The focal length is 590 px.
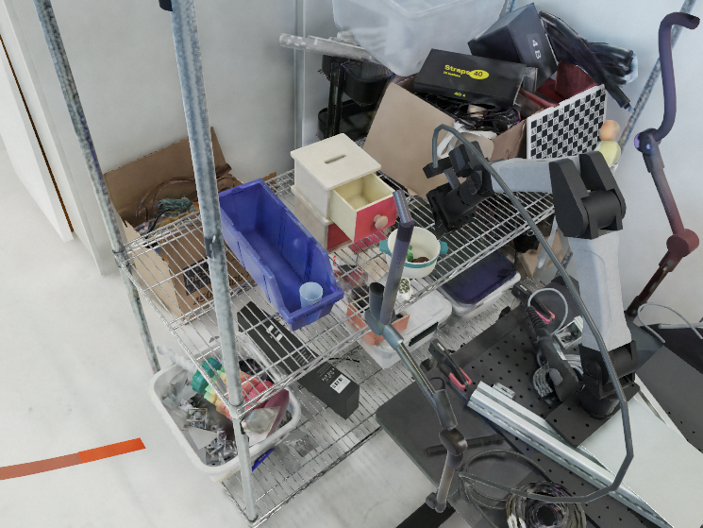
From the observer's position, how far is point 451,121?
4.934 feet

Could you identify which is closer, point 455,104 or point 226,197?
point 226,197

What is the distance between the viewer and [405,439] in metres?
1.07

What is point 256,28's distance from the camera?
2.03m

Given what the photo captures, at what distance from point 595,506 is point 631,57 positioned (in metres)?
1.12

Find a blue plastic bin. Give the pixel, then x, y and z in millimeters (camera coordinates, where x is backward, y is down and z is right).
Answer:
(267,246), at (-1431, -43, -203)

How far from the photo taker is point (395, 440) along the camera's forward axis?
1.08m

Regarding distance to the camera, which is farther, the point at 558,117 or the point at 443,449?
the point at 558,117

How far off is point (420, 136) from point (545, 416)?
791mm

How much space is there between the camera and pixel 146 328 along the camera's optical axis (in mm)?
1593

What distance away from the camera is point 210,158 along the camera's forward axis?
714 mm

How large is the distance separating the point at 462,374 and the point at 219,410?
746 millimetres

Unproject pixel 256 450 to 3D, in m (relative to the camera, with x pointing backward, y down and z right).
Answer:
(-1.550, 0.486, -0.249)

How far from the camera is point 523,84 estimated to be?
158.7cm

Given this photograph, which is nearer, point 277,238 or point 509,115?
point 277,238

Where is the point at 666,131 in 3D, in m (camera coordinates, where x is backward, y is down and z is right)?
(-1.083, -0.243, 0.579)

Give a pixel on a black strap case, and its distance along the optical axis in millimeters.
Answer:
(466, 70), 1567 millimeters

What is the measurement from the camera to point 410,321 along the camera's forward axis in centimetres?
183.9

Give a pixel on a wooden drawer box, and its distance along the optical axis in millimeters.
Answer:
(351,195), 1381 millimeters

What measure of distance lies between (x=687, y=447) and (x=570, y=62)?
1.09 meters
